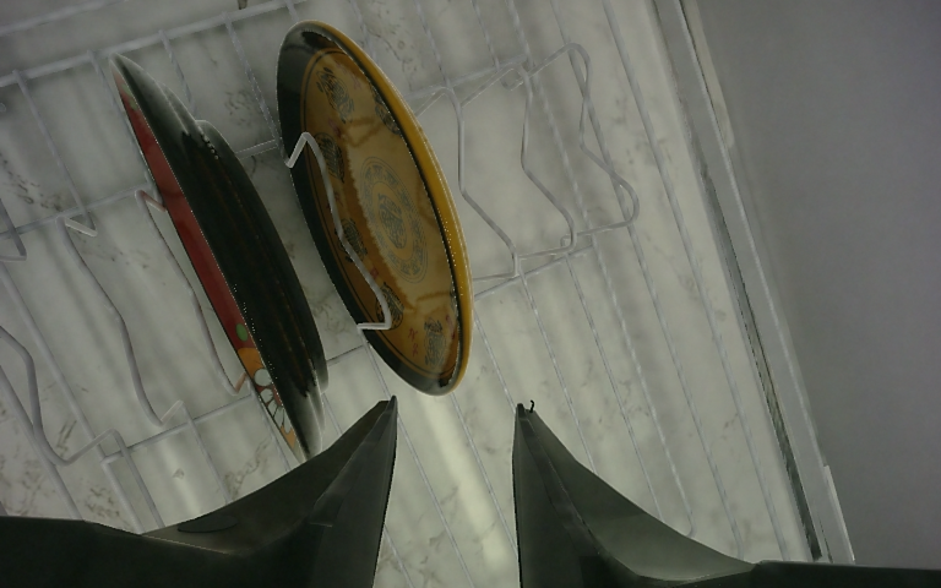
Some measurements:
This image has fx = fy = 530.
[request] Tell me whether the white dish rack at 10,397 is left or right of the end effector.
[reply] Left
[request] Compute the distance along the gripper's forward axis from the finger tips to the white dish rack at 10,397. Give it in centimeters.
[reply] 3.5 cm
[request] How far in front of the end effector tip, along its axis, is the red floral plate at 270,349? Give it in centimeters.
[reply] 0.6 cm
[request] So is the red floral plate at 270,349 left of the fingers, or right of them?
[reply] Left
[request] how much to nudge the hand left or right for the point at 391,56
Give it in centimeters.
[reply] 4.6 cm left
[request] does the point at 461,132 fall within 28 cm of gripper tips
[reply] Yes
[request] how far away is the point at 391,56 from the camera in this shot
Give it in centimeters.
[reply] 29.2 cm
[request] What distance is the point at 374,134 from the robot's fingertips? Give it in centimeters.
[reply] 11.4 cm
